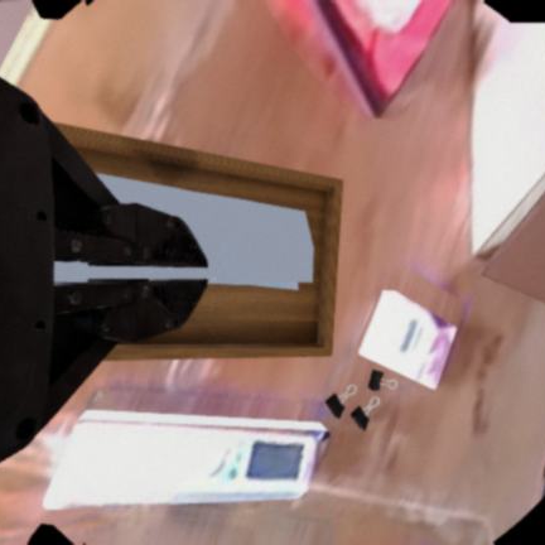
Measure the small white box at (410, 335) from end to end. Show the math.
Physical size ~ 7.2 cm
Opposite edges: (394, 370), (424, 307)
Size in the image = sqrt((424 - 394)**2 + (370 - 307)**2) = 70 px
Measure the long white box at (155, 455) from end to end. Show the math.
Physical size ~ 20.3 cm
Opposite edges: (59, 460), (325, 448)
Size in the image = sqrt((325 - 59)**2 + (460 - 448)**2) = 266 px
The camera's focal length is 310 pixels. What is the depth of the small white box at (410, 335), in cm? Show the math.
Distance from the camera = focal length * physical size / size in the image = 310 * 7.2 / 70 = 31.9 cm
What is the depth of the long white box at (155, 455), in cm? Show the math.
Distance from the camera = focal length * physical size / size in the image = 310 * 20.3 / 266 = 23.7 cm
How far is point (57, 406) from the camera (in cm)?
9.6
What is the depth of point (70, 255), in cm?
9.2
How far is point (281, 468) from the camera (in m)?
0.272
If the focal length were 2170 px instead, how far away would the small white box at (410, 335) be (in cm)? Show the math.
Distance from the camera = focal length * physical size / size in the image = 2170 * 7.2 / 70 = 223.2 cm
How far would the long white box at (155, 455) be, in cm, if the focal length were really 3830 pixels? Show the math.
Distance from the camera = focal length * physical size / size in the image = 3830 * 20.3 / 266 = 292.3 cm
